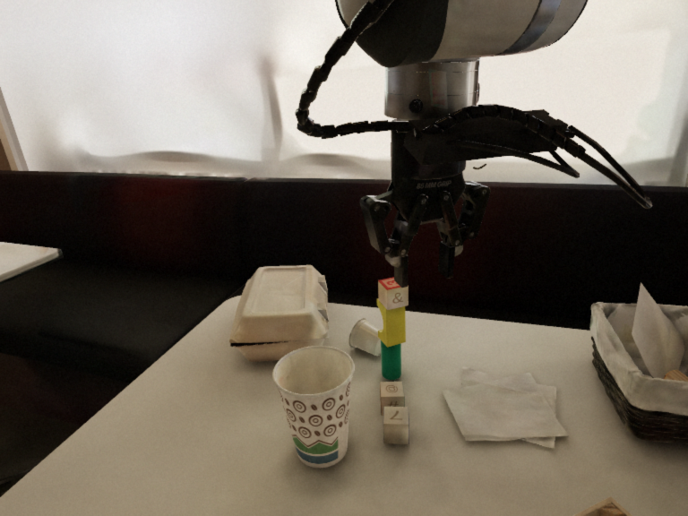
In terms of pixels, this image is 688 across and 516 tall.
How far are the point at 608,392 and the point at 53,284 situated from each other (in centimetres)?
179.2

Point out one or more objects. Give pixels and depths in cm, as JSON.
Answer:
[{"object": "small white cylinder", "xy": [368, 335], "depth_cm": 69.3}, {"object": "white napkins", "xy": [517, 399], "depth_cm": 59.2}, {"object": "white paper", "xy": [655, 326], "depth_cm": 58.3}, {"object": "white takeout container", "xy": [285, 323], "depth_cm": 68.0}, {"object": "patterned paper cup", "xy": [303, 398], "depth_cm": 46.3}]

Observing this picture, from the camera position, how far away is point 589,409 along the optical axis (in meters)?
0.574

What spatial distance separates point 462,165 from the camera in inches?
17.45

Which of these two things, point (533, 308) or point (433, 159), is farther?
point (533, 308)

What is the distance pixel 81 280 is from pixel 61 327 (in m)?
0.361

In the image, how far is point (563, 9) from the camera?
30.9 centimetres

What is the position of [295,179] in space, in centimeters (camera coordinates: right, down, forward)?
(-15.7, -25.2, 147.4)

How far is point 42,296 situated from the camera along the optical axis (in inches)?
63.10

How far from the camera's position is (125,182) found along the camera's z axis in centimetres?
168.0

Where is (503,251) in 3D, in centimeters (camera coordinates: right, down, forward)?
(43.4, -1.8, 125.2)

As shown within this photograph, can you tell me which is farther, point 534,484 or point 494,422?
point 494,422

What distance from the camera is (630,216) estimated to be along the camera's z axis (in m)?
1.125

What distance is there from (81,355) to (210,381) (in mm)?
832

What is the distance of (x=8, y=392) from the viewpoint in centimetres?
171.7

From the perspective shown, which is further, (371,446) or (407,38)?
(371,446)

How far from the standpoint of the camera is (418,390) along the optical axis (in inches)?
24.70

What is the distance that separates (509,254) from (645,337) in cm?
70.6
